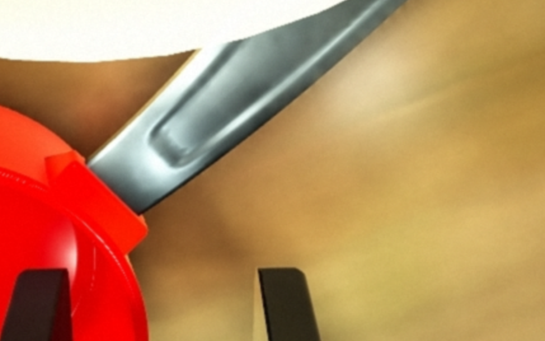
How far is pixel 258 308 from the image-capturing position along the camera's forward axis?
103mm

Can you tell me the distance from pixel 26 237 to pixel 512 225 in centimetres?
8.7

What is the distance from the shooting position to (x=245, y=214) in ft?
0.443

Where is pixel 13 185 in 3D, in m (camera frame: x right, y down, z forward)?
(-0.033, 0.002, 0.091)

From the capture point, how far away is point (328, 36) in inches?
4.02

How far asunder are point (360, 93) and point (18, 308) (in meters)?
0.064

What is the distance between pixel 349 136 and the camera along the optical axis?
0.424ft

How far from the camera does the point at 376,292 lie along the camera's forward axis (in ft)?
0.484

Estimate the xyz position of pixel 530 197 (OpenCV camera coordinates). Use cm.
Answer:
(4.5, 0.4, 14.0)

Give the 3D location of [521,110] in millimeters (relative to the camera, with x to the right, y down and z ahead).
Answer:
(41, -10, 130)

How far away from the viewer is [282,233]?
0.453 feet

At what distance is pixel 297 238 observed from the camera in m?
0.139

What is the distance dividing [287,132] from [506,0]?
0.040 meters

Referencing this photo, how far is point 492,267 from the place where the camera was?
0.147 meters

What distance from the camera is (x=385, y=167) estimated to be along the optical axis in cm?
13.3
